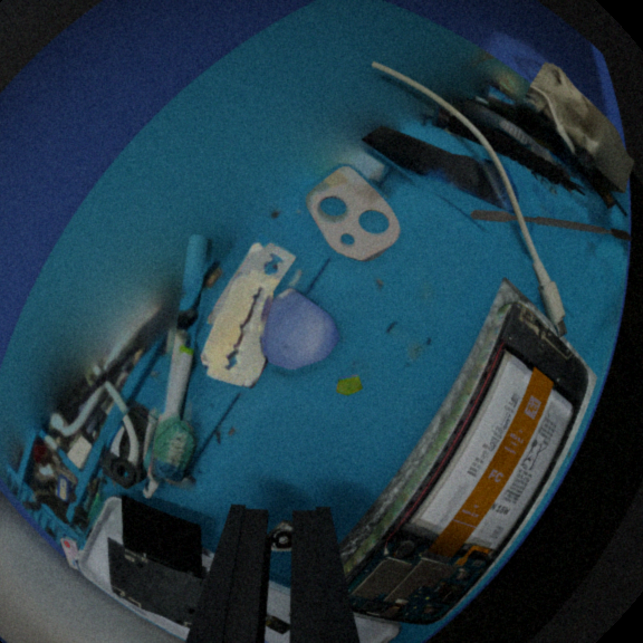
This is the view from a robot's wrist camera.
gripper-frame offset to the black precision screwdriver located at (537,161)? 138 millimeters right, 145 millimeters up, 73 millimeters forward
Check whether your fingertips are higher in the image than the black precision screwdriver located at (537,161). No
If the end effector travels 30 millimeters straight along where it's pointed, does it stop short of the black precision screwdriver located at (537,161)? Yes
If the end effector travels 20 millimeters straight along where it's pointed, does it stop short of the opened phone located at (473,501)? No
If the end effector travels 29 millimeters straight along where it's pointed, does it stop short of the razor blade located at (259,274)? Yes
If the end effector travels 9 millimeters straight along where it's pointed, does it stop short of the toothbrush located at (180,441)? Yes
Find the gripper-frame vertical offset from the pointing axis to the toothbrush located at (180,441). 22 millimeters up
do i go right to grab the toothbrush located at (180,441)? No
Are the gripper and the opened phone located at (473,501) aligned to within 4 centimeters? No
